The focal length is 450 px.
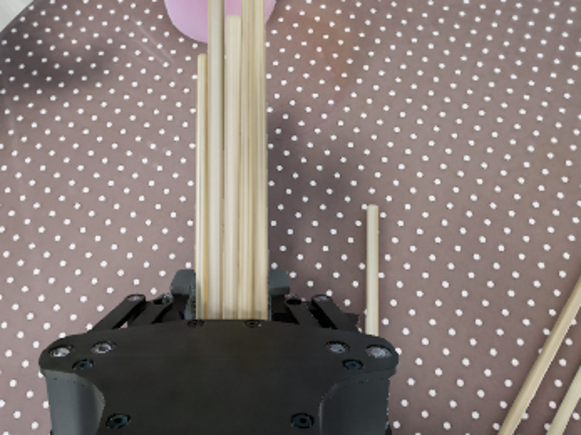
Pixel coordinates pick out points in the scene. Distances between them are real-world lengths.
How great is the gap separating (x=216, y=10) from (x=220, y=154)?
0.06m

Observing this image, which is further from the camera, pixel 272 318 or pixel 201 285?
pixel 201 285

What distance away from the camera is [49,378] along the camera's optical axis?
102mm

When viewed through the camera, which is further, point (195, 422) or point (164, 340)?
point (164, 340)

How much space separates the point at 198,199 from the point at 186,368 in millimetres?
85

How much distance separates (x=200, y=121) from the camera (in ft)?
0.59

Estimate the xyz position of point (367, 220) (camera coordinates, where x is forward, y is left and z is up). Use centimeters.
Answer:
(28.7, -4.8, -0.2)

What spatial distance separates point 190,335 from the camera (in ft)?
0.39

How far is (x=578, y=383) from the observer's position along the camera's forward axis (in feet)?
0.85

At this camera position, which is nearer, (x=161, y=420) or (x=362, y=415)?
(x=161, y=420)

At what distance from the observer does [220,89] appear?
17.8cm

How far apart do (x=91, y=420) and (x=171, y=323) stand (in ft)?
0.11

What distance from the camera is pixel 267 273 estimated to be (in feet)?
0.58

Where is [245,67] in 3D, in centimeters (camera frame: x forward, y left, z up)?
(17.9, 1.8, 5.9)

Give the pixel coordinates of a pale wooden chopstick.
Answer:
(374, 270)

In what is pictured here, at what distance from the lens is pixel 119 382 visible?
9.8cm

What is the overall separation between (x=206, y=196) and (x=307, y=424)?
109mm

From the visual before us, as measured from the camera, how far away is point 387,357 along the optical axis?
4.46 inches
